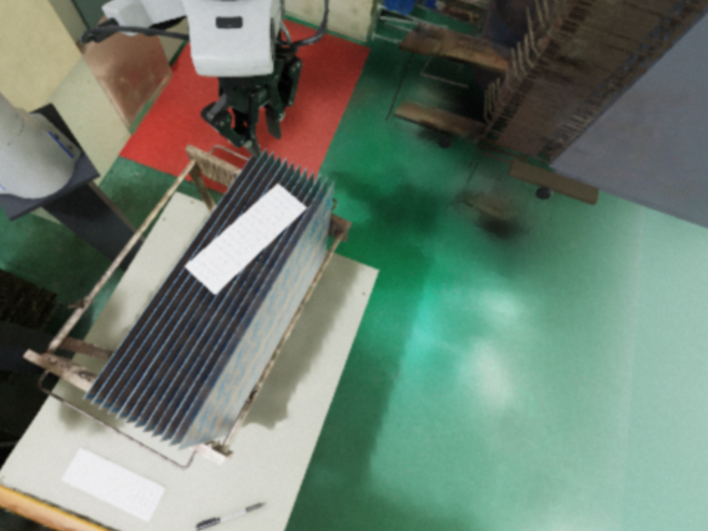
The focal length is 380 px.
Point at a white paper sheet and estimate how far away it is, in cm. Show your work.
Position in the image: (84, 469)
Edge pixels: (71, 463), (156, 504)
Span in pixels = sqrt((156 - 71)^2 + (504 - 463)^2) = 94 px
Actual span ≈ 20.9 cm
Distance = focal length * actual span / span in pixels = 380 * 20.9 / 94 = 84.5 cm
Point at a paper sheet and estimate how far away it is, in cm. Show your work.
Position in the image: (216, 268)
Edge pixels: (199, 280), (291, 194)
Span in pixels = sqrt((291 - 199)^2 + (280 - 194)^2) = 126 px
Actual span ≈ 21.4 cm
Distance = focal length * actual span / span in pixels = 380 * 21.4 / 126 = 64.5 cm
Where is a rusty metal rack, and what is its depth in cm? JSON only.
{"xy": [79, 379], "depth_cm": 69.5}
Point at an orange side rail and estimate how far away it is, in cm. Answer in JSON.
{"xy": [56, 522], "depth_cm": 79.3}
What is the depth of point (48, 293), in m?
1.569
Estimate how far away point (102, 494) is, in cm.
83.0
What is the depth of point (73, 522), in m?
0.796
